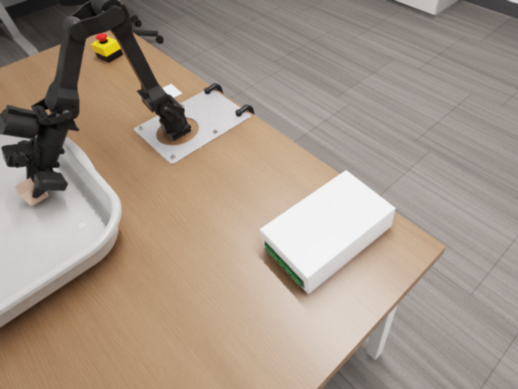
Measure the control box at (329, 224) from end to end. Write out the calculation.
Physical size ≈ 27.2 cm
Edge pixels: (280, 265), (372, 190)
Size in the image = sqrt((372 - 280)^2 + (265 - 190)^2) = 119 px
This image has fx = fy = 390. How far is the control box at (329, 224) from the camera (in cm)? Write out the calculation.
Depth = focal length * physical size / size in the image = 390 * 27.2 / 119 = 89.1 cm
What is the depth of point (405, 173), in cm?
203.7
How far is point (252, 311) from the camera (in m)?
0.808
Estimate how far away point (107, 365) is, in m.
0.748
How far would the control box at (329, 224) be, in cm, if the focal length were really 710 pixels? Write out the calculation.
Depth = focal length * physical size / size in the image = 710 * 27.2 / 119 = 162.3 cm
